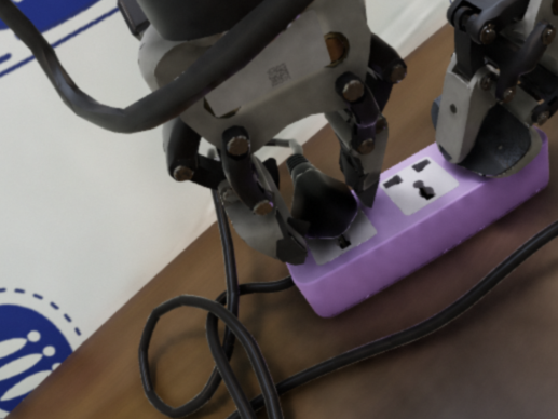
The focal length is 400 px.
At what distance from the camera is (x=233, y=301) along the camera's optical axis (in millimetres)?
206

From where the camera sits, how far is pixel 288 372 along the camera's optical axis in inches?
7.66

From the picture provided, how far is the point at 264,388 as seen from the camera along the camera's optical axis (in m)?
0.168

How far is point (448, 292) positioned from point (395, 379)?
0.168 feet

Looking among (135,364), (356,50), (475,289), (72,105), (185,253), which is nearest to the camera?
(72,105)

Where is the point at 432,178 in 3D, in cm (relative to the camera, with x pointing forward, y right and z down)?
(20.2, 8.0, -1.7)

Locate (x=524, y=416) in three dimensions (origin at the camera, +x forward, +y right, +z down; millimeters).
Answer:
(126, 99, 80)

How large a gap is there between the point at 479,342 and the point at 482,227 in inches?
2.65

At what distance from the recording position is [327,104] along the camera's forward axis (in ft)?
0.455

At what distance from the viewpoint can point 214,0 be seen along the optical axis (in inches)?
3.67

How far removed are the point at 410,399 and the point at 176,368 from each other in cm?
14.2

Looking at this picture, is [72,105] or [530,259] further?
[530,259]

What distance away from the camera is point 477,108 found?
0.163 metres

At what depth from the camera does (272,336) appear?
0.710ft

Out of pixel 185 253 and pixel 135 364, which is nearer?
pixel 135 364

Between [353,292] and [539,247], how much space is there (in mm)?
94

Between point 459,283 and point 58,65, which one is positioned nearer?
point 58,65

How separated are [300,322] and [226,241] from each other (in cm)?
6.1

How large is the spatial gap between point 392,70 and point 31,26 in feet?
0.413

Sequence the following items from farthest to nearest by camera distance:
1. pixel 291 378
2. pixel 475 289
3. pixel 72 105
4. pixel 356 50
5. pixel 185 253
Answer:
1. pixel 185 253
2. pixel 291 378
3. pixel 475 289
4. pixel 356 50
5. pixel 72 105

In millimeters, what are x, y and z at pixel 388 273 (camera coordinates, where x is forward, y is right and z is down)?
(199, 56, 32)

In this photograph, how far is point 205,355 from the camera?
227 millimetres

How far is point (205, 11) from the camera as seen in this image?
96 millimetres
